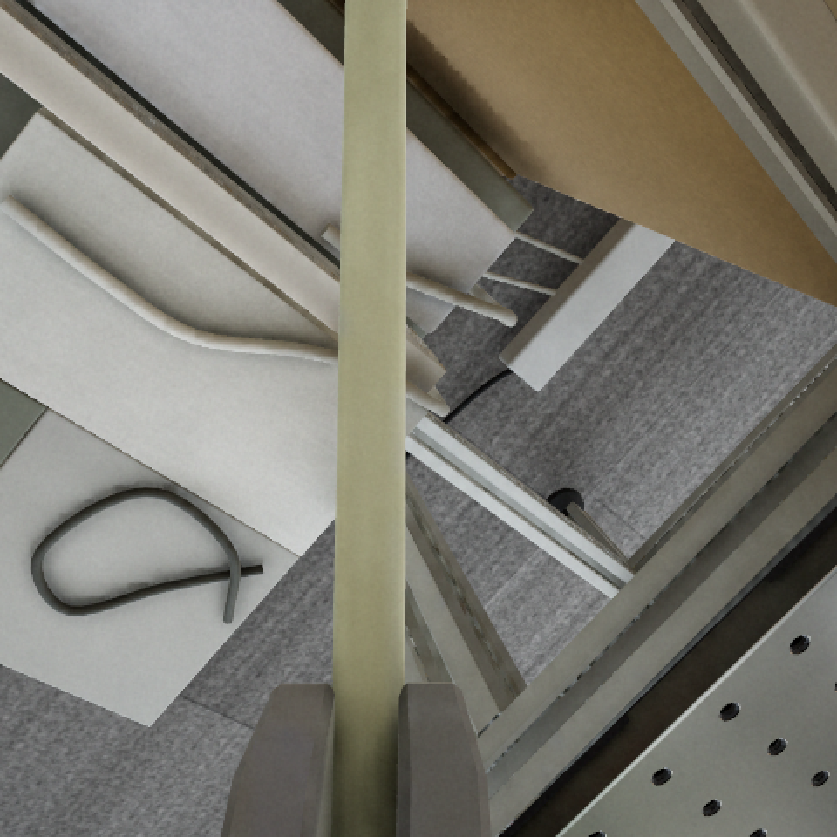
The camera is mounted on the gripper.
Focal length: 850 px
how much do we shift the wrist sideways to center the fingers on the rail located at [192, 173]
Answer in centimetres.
left: 10.3 cm
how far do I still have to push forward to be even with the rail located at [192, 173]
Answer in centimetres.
34.0 cm
